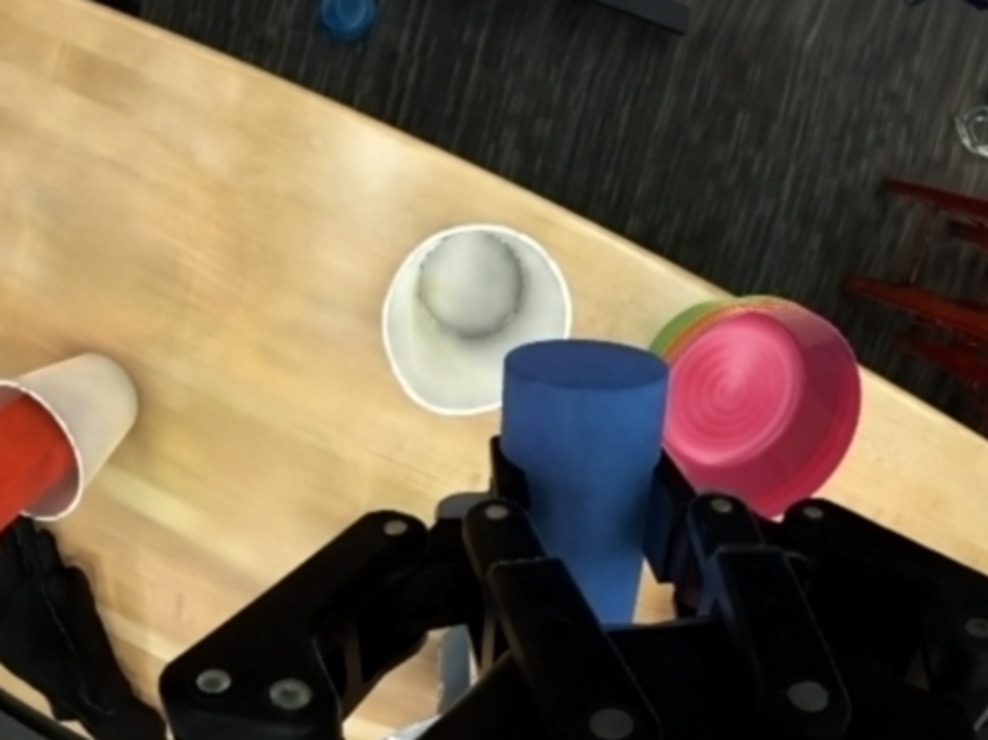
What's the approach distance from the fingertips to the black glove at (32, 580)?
around 18 cm

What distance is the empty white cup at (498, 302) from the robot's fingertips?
around 19 cm

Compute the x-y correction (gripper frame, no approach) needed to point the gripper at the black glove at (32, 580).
left 34 cm, down 21 cm

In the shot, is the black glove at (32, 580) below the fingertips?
yes

